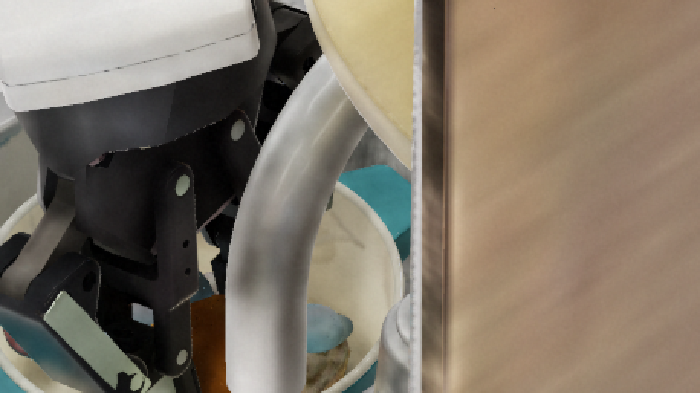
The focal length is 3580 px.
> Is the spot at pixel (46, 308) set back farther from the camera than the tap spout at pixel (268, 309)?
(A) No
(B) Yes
B
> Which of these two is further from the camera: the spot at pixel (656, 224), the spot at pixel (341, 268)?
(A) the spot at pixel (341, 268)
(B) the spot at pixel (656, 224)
A
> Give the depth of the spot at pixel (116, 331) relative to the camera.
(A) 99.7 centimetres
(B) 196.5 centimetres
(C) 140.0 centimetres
A
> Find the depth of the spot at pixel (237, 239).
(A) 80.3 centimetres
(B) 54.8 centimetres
A
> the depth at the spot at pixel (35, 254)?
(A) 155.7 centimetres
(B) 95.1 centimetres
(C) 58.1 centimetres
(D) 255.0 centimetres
B
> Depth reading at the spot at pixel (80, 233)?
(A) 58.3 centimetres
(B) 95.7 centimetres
B
